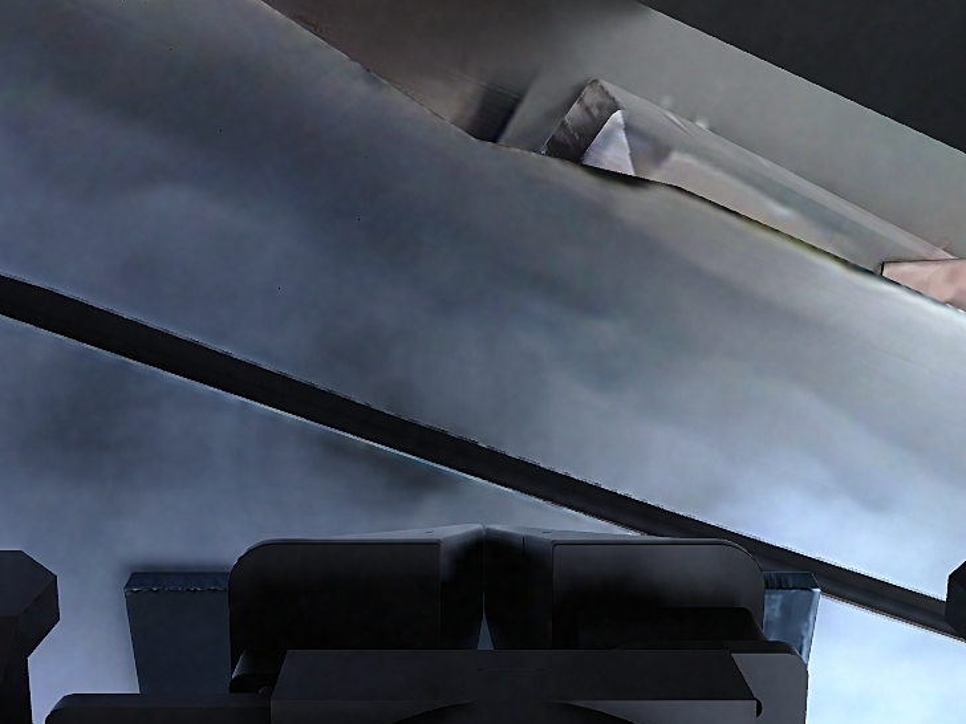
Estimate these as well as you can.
**Question:** So is the spot at (909, 600) left of the fingers, or right of them?
A) right
B) left
**Answer:** A) right

**Question:** Would a 10 cm advance of the TCP along its approach vector fall short of the spot at (909, 600)?
A) Yes
B) No
**Answer:** B) No

